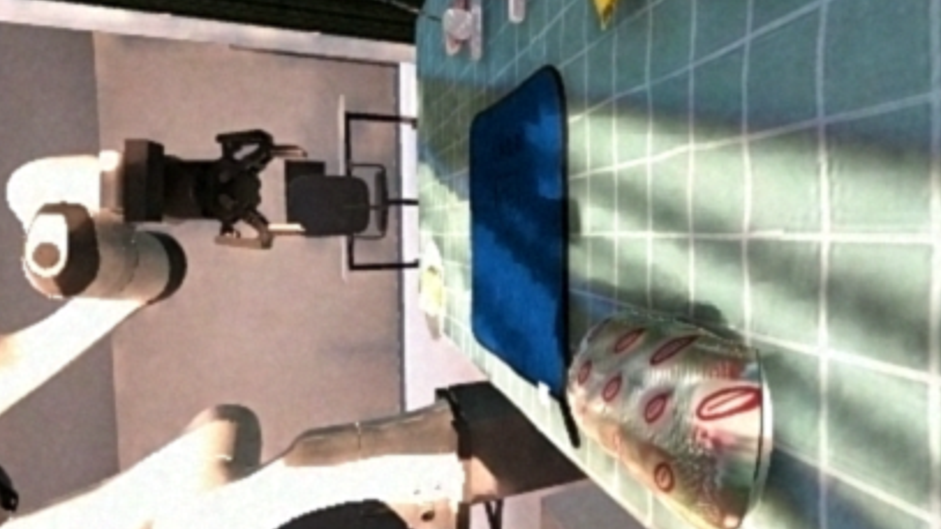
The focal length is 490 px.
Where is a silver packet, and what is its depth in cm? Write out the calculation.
Position in the image: (630, 407)
Endpoints: (594, 327), (767, 475)
Apparent size = √((767 − 594)² + (475 − 327)²) = 228 px
Real size ≈ 12.8 cm
Depth = focal length × real size ÷ apparent size = 490 × 12.8 ÷ 228 = 27.5 cm
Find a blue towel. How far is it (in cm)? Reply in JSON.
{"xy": [516, 139], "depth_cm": 50.1}
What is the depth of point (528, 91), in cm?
46.5
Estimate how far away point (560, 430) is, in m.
0.433
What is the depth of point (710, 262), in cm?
25.8
